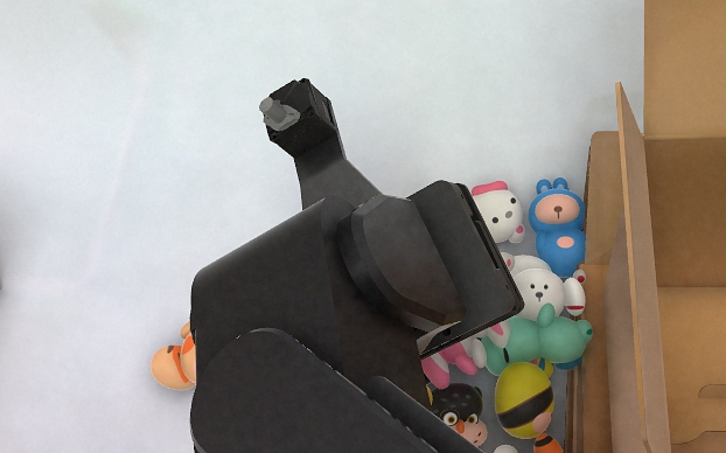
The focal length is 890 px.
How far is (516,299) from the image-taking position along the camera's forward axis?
0.401 m

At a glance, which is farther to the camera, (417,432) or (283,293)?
(283,293)

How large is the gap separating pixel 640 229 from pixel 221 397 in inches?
6.06

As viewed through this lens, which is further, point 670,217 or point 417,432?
point 670,217

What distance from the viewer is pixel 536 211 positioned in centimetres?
52.3

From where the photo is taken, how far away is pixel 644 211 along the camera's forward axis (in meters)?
0.330

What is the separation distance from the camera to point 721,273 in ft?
1.536

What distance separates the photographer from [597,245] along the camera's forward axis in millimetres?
509

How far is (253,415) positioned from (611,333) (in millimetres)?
260

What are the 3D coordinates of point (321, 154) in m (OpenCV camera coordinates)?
(-0.019, -0.033, 0.414)

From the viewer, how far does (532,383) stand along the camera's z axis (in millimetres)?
464

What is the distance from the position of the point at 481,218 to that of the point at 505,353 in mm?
98

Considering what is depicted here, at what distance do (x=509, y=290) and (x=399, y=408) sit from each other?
0.162m

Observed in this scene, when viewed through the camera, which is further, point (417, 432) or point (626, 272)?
point (626, 272)

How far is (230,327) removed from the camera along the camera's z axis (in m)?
0.297

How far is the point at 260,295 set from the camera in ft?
0.973

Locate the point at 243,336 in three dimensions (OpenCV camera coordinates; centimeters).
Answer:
(-3.7, 3.4, 27.3)

